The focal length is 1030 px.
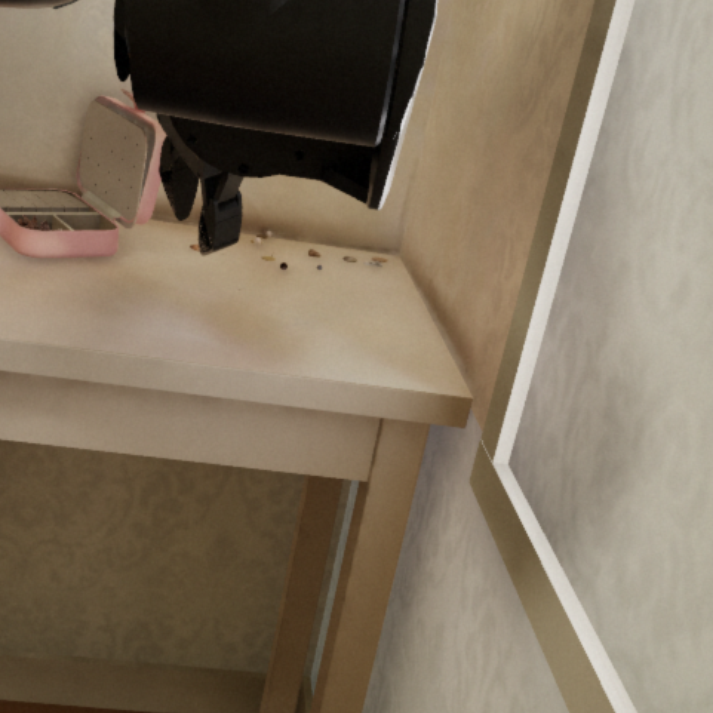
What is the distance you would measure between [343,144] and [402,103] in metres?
0.109

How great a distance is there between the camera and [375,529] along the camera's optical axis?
0.964m

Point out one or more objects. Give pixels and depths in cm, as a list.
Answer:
- pink jewelry box [110,144]: 110.2 cm

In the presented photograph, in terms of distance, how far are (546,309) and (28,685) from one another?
1071 mm

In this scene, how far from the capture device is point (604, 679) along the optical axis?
563 millimetres

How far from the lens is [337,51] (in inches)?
15.22

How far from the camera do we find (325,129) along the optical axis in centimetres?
41.2

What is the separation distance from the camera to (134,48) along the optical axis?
15.27 inches

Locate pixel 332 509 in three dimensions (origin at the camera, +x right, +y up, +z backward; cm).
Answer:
(-3.1, -19.8, -133.6)

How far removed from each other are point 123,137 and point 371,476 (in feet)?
1.477

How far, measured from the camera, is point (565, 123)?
72.6cm

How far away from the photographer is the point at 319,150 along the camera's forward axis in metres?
0.504

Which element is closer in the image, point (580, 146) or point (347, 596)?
point (580, 146)

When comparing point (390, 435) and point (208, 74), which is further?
point (390, 435)

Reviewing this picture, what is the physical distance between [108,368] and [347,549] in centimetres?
30.8

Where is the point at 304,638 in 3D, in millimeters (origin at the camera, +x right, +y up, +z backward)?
(-72, -387, -1411)

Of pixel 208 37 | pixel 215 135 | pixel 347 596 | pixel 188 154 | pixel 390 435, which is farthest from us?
pixel 347 596

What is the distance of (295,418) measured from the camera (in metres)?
0.921
